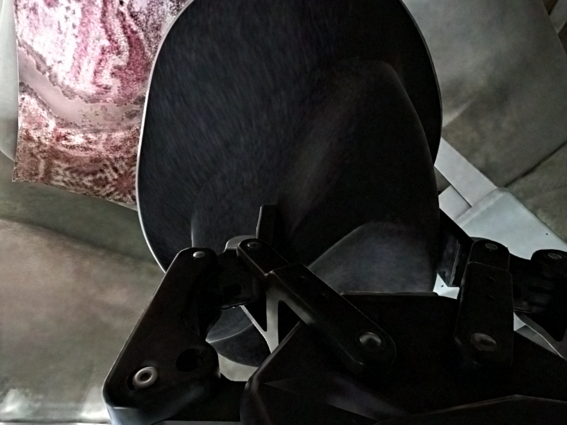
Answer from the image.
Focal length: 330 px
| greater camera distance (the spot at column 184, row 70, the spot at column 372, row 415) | spot at column 184, row 70 |
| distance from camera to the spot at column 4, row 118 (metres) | 0.378 |
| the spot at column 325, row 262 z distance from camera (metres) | 0.155 |
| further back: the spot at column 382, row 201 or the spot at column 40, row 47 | spot at column 40, row 47 |
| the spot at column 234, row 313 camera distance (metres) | 0.173 |
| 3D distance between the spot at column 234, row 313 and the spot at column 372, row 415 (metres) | 0.116 |
